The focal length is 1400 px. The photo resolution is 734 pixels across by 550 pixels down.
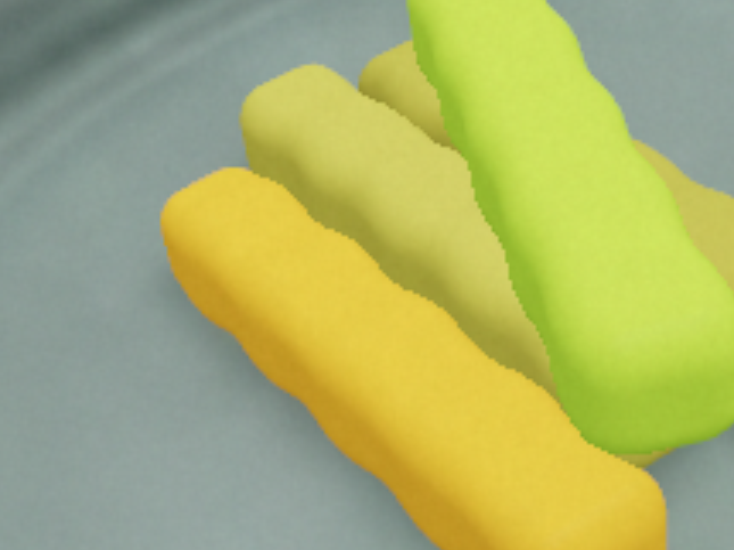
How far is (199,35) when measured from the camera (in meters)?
0.166

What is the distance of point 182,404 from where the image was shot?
11.9 centimetres

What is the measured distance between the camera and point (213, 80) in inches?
6.23

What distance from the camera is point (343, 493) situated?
0.110 m

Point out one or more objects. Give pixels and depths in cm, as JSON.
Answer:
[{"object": "yellow-orange stick", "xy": [462, 421], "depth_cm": 9.8}]

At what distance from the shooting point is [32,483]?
0.114 meters

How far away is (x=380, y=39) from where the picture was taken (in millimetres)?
160

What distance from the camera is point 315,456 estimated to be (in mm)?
113
